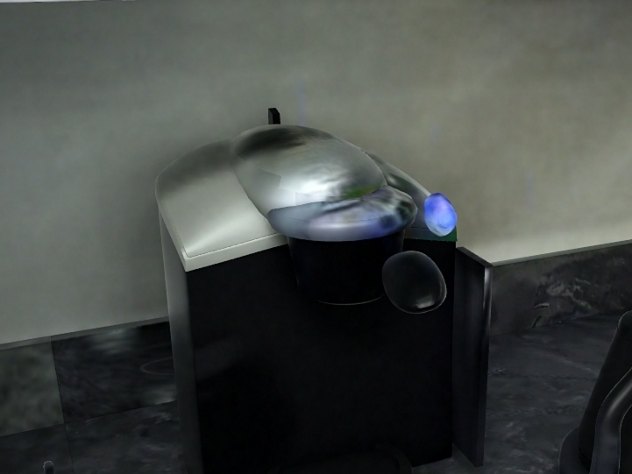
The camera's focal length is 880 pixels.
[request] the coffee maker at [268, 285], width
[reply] Approximately 28.8 centimetres.
